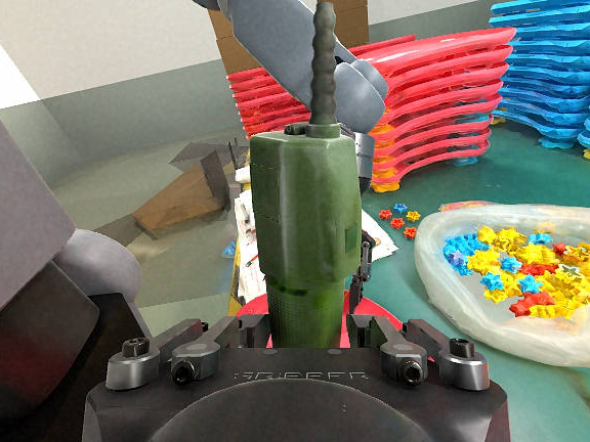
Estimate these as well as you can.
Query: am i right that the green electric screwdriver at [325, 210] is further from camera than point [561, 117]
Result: No.
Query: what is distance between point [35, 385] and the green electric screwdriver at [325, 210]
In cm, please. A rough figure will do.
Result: Roughly 29 cm.
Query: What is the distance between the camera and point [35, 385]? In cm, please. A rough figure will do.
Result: Roughly 23 cm.
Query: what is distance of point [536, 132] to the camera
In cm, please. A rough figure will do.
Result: Roughly 72 cm.
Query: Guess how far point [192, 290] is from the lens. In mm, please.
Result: Roughly 1553 mm.
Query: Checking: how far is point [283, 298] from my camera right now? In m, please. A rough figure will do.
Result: Roughly 0.12 m.
